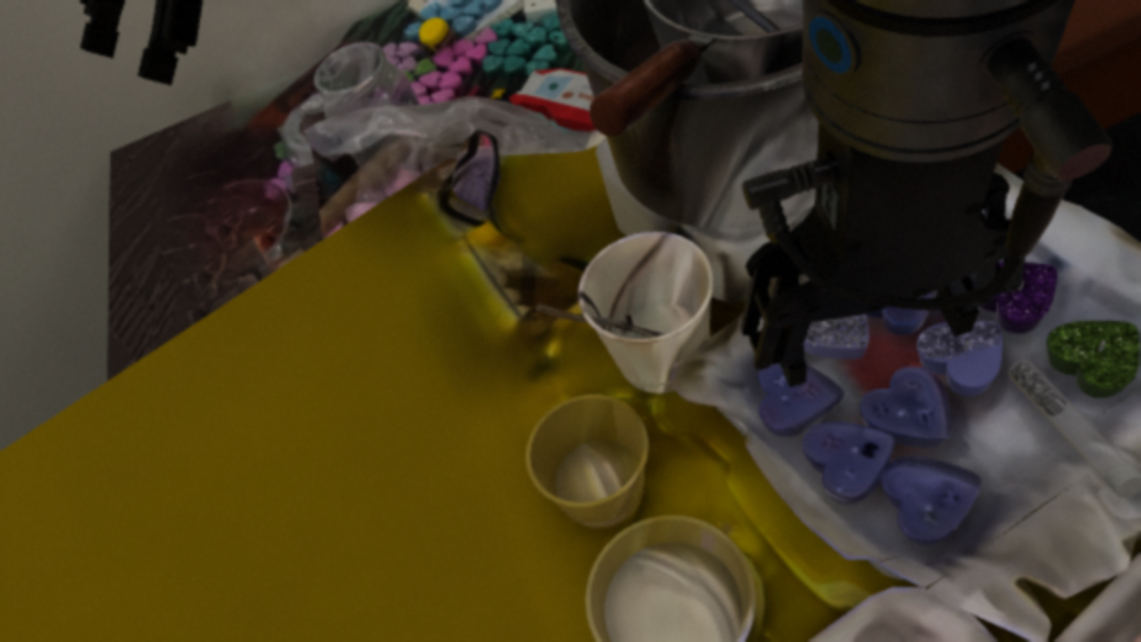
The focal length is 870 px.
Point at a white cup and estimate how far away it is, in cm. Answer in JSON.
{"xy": [664, 279], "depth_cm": 44.9}
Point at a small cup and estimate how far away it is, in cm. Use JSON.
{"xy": [585, 446], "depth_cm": 42.7}
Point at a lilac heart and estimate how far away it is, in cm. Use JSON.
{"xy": [911, 421], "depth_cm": 38.5}
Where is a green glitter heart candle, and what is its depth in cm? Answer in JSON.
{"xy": [1084, 353], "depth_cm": 38.5}
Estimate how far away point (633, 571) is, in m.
0.375
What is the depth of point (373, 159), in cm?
102.4
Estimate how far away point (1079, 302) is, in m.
0.409
